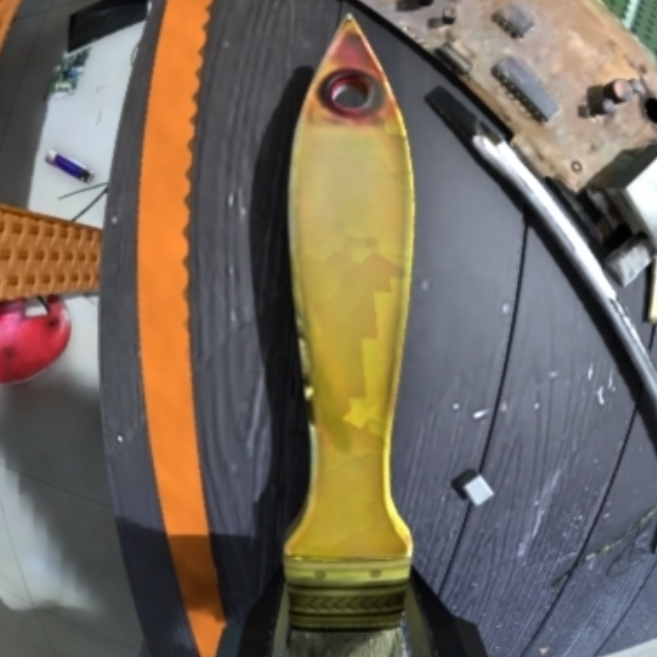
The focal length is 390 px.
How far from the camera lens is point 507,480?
4.40 inches

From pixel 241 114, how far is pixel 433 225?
0.062 metres

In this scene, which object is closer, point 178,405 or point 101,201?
point 178,405

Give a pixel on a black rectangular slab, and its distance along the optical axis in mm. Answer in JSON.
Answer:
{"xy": [115, 14], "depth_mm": 414}

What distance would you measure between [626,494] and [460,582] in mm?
75

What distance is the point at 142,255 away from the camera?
100 mm

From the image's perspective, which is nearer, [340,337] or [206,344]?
[340,337]

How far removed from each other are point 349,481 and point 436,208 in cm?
7.4

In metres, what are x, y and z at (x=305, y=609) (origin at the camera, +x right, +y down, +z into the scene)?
(-0.007, 0.080, 0.092)

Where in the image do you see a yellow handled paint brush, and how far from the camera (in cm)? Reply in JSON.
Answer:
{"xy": [335, 596], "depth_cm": 9.1}

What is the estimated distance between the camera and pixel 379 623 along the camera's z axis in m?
0.093

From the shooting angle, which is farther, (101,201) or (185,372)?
(101,201)

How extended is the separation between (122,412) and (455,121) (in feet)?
0.427

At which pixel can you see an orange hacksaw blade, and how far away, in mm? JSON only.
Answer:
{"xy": [176, 122], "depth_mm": 95}

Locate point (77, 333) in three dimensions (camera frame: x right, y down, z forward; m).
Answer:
(-0.363, 0.000, 0.488)

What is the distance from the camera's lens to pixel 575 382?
0.351 ft

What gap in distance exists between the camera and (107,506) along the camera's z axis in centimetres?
52.8

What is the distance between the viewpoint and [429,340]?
0.106m

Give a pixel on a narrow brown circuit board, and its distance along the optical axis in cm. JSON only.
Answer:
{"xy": [645, 201], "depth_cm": 7.9}

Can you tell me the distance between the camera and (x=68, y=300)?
18.96 inches

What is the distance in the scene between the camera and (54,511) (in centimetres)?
53.3
